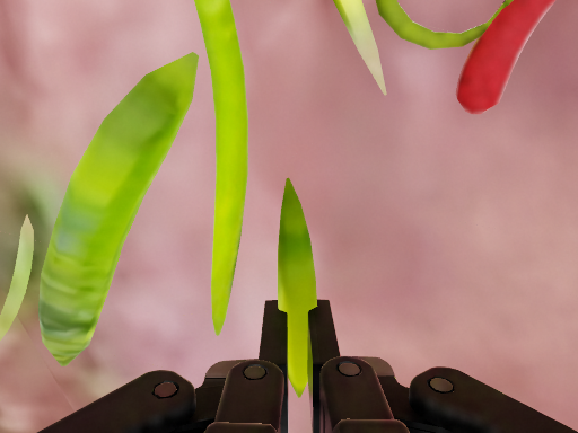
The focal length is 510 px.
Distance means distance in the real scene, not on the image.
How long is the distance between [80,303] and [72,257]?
21 millimetres

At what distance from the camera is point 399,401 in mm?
107

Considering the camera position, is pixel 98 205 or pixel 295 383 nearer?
pixel 295 383

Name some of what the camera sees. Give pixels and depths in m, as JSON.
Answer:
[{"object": "small red pepper", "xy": [509, 25], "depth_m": 0.185}, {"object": "curled green pepper", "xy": [438, 40], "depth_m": 0.195}]

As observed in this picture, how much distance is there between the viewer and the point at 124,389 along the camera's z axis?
10.1cm

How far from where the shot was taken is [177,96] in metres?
0.186

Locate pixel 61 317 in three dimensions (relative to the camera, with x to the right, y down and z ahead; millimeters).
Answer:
(-91, 40, 204)

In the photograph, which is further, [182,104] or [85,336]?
[85,336]

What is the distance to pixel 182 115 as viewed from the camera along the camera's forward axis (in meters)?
0.194

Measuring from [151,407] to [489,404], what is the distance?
6.4cm

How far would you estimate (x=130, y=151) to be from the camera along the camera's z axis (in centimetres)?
18.5

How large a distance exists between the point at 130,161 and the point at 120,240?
1.50 inches

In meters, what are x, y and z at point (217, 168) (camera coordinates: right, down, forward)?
(-0.029, -0.019, 0.206)

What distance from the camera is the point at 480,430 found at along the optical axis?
0.093 m

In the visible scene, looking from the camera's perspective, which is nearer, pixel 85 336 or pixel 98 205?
pixel 98 205

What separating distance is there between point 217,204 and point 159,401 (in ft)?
0.389

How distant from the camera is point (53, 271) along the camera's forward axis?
19.8cm

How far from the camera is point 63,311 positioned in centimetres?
20.3
